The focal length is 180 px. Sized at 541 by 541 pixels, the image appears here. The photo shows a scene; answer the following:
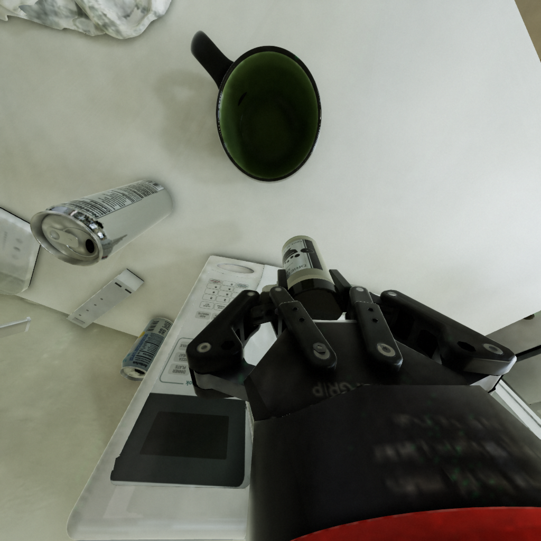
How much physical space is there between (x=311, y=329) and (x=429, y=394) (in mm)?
47

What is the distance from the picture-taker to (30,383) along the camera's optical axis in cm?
35.5

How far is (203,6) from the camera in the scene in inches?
7.36

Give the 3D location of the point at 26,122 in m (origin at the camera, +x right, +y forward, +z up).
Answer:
(-0.318, 0.239, 0.193)

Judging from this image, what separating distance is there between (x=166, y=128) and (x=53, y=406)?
0.537m

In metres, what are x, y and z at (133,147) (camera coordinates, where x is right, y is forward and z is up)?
(-0.190, 0.255, 0.170)

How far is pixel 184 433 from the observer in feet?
0.440

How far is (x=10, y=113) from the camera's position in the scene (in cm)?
23.4

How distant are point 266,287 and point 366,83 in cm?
27.4

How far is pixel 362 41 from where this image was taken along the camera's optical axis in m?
0.200

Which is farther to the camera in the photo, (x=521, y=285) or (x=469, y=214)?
(x=521, y=285)

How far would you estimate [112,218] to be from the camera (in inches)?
7.17

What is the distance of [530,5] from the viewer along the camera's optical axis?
0.643 m

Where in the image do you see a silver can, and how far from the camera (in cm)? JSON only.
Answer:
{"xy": [115, 221], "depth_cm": 18.4}

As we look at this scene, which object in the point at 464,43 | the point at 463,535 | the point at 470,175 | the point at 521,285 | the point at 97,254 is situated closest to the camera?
the point at 463,535

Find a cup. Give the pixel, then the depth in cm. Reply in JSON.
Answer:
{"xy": [253, 90], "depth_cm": 21.0}

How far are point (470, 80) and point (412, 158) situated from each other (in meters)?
0.085

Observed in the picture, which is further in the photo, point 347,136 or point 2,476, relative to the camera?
point 2,476

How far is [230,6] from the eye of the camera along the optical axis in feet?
0.613
